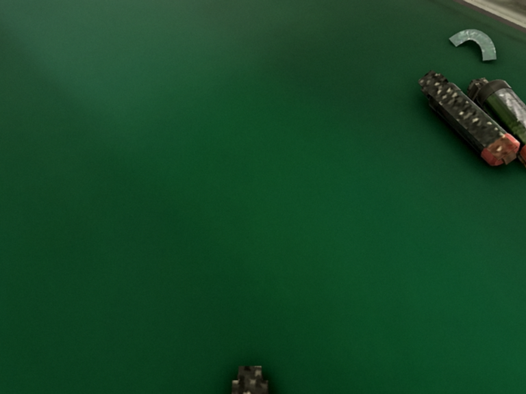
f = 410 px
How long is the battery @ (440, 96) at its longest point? 3 inches
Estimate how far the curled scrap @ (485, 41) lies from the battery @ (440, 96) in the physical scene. 3 inches
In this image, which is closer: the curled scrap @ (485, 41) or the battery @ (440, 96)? The battery
